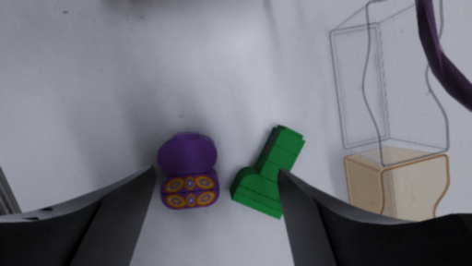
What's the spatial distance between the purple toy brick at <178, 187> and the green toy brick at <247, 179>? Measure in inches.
The segment joining the purple toy brick at <178, 187> and the green toy brick at <247, 179> has a length of 3.0 in.

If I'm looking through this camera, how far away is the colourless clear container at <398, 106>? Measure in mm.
The colourless clear container at <398, 106> appears at a camera distance of 269 mm.

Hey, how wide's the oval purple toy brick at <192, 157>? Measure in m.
A grasp on the oval purple toy brick at <192, 157> requires a jaw opening of about 0.063 m.

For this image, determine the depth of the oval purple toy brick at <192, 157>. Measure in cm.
From the viewpoint of this photo, the oval purple toy brick at <192, 157> is 23.2 cm away.

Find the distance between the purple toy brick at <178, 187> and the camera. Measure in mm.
In camera coordinates, the purple toy brick at <178, 187> has a depth of 234 mm.

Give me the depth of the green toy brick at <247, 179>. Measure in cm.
From where the picture was taken, the green toy brick at <247, 179> is about 24.3 cm away.

